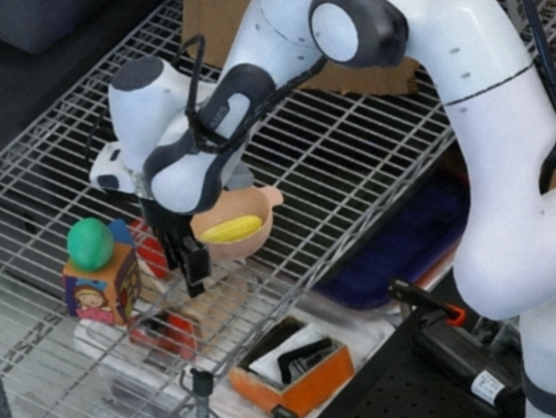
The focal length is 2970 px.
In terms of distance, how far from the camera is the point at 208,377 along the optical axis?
339.4 centimetres

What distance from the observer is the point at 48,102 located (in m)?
4.519

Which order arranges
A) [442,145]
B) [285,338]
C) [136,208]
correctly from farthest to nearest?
[136,208], [285,338], [442,145]

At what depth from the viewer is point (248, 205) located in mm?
4046

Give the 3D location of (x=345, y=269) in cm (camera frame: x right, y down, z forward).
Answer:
(10.2, 9.1, 446.0)

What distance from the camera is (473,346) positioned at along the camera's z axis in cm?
370.8

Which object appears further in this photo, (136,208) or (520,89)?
(136,208)

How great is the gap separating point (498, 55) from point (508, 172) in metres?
0.128

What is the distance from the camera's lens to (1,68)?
4.571 metres

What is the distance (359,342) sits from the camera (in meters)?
4.455

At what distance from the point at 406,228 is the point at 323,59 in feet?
3.863

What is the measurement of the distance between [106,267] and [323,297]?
2.244 ft

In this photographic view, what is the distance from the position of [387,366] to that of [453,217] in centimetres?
79.4

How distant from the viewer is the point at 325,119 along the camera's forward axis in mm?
4693

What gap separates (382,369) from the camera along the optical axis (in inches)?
148.24

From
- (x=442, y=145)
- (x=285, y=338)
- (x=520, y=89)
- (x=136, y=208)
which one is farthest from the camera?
(x=136, y=208)

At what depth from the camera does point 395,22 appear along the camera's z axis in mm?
3263

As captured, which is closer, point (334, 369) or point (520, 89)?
point (520, 89)

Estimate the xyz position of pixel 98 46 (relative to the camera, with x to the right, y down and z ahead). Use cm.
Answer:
(-27.5, -24.9, 457.1)

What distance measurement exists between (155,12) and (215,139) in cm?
93.5

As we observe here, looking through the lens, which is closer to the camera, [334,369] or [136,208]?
[334,369]

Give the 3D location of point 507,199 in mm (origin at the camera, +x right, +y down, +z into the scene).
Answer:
(251, -10, 3263)

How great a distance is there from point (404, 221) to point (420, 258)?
8.6 cm
